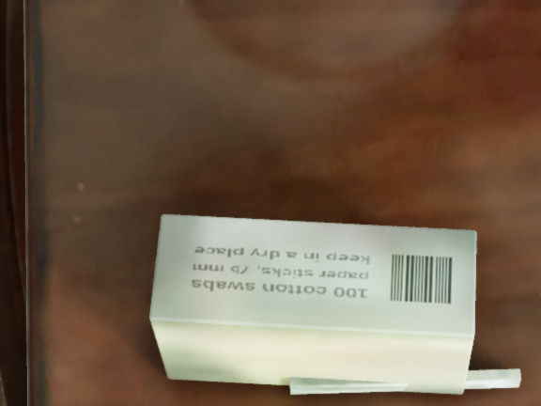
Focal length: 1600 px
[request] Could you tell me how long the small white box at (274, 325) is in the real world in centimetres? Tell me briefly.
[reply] Best guess, 10.2 centimetres.
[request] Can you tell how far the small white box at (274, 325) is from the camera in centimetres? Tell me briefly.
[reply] Depth: 50.2 centimetres.
